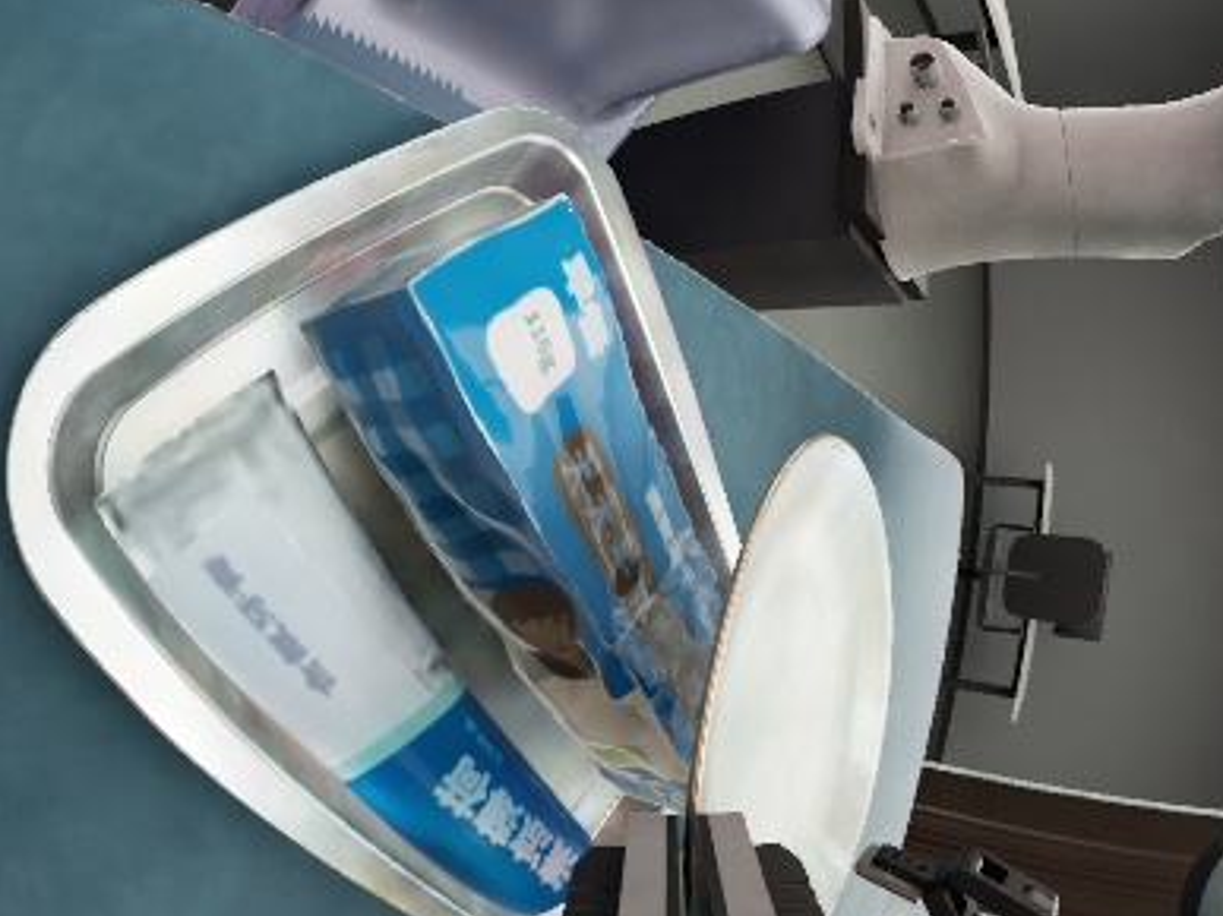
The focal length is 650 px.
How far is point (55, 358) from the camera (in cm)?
7.4
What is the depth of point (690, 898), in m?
0.09
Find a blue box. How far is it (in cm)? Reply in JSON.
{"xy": [513, 481], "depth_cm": 11.6}
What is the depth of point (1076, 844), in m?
1.01
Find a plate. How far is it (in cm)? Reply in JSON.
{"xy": [794, 598], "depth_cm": 15.1}
